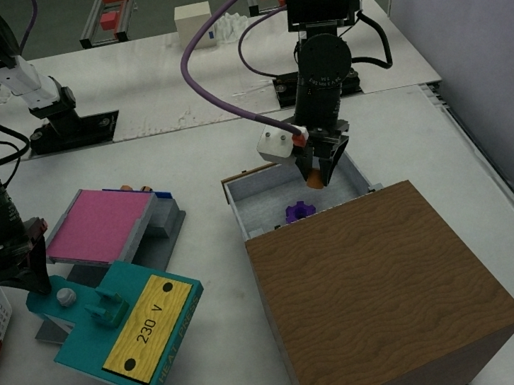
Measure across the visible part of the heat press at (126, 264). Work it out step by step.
Physical size: about 27.7 cm
Edges: (81, 373), (156, 195)
Size in pixels = sqrt((156 - 81)^2 + (373 - 195)^2) = 193 px
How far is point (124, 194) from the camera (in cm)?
65.5
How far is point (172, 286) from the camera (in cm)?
49.3
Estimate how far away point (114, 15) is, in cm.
137.5
